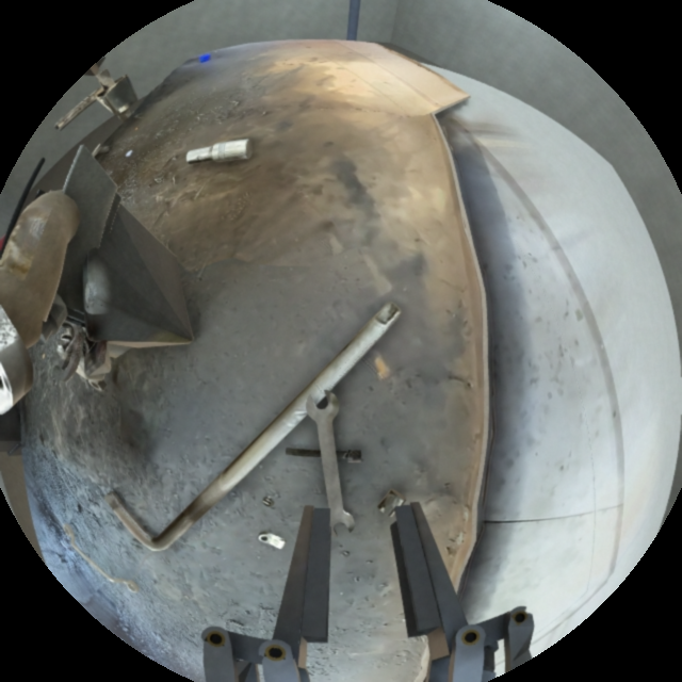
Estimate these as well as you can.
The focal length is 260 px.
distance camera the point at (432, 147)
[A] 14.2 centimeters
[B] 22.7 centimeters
B
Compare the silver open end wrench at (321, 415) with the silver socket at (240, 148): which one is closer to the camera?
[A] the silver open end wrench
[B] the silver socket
A
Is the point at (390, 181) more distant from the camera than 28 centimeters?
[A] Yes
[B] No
B
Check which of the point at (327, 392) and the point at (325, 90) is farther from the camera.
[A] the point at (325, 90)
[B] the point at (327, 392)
A
